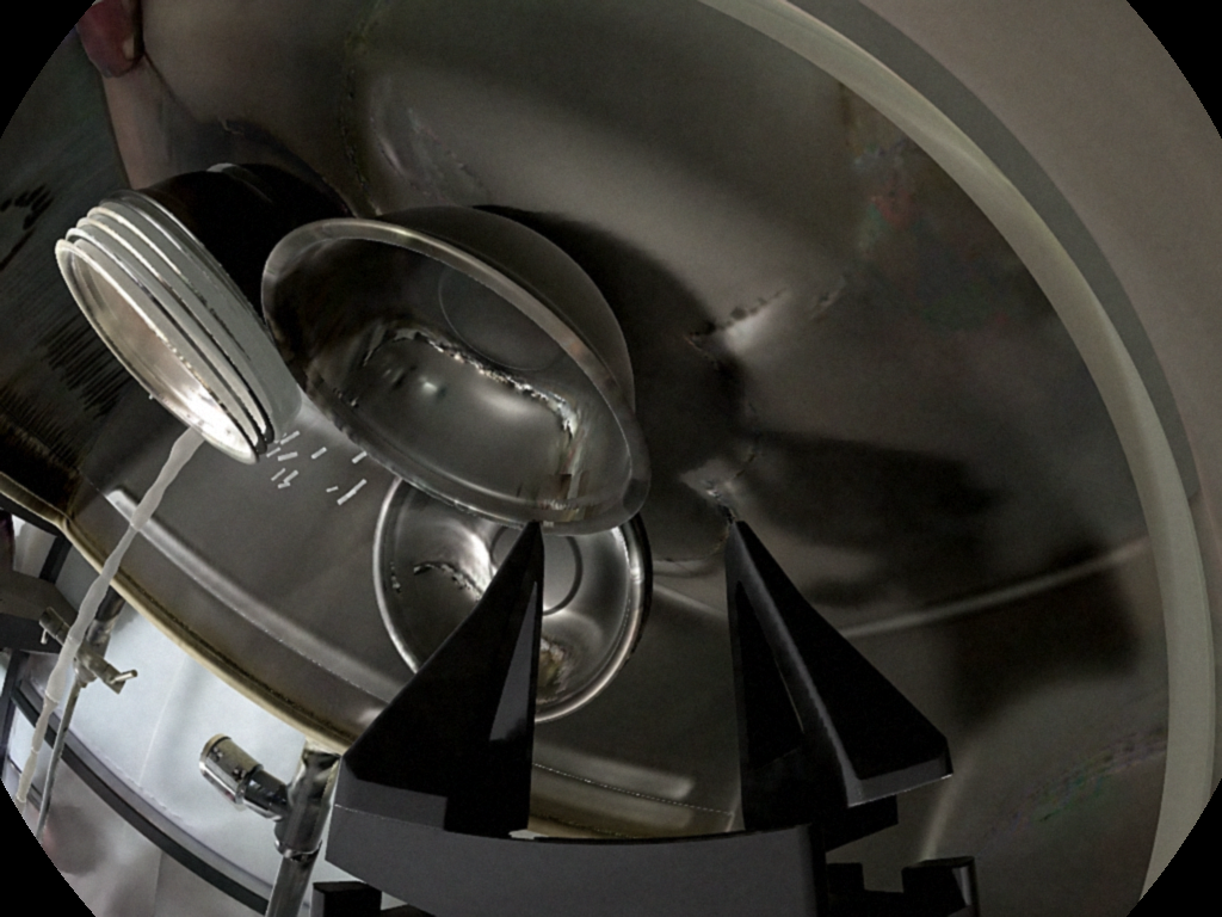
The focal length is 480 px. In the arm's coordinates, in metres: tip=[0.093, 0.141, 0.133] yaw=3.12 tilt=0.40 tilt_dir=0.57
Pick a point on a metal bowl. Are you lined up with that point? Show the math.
Metal bowl: pixel (415, 294)
Spot straight below the gripper: (700, 344)
Offset right in the image ≈ -0.120 m
Offset up in the image ≈ -0.002 m
Image right, in the arm's axes = (cos(yaw), sin(yaw)) = (cos(3.12), sin(3.12)) = (-1.000, 0.022)
Image up, in the arm's axes = (-sin(yaw), cos(yaw)) = (-0.022, -1.000)
Move = offset right × image right + offset up × image up = -0.120 × (-1.000, 0.022) + (-0.002) × (-0.022, -1.000) = (0.120, -0.001) m
New position = tip + move = (0.093, 0.141) + (0.120, -0.001) = (0.213, 0.140) m
Distance to move = √(0.120² + (-0.001)²) = 0.120 m
Lined up (within 0.02 m)? 0.120 ≥ 0.02, so no
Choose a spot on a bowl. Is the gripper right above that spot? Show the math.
Bowl: pixel (209, 361)
Spot straight below the gripper: (700, 344)
Offset right in the image ≈ -0.154 m
Offset up in the image ≈ 0.030 m (measured in the arm's xy plane; from this camera angle, the point appears below the landing spot)
Image right, in the arm's axes = (cos(yaw), sin(yaw)) = (cos(3.12), sin(3.12)) = (-1.000, 0.022)
Image up, in the arm's axes = (-sin(yaw), cos(yaw)) = (-0.022, -1.000)
Move = offset right × image right + offset up × image up = -0.154 × (-1.000, 0.022) + 0.030 × (-0.022, -1.000) = (0.153, -0.033) m
New position = tip + move = (0.093, 0.141) + (0.153, -0.033) = (0.246, 0.108) m
Distance to move = √(0.153² + (-0.033)²) = 0.157 m
Lined up (within 0.02 m)? 0.157 ≥ 0.02, so no
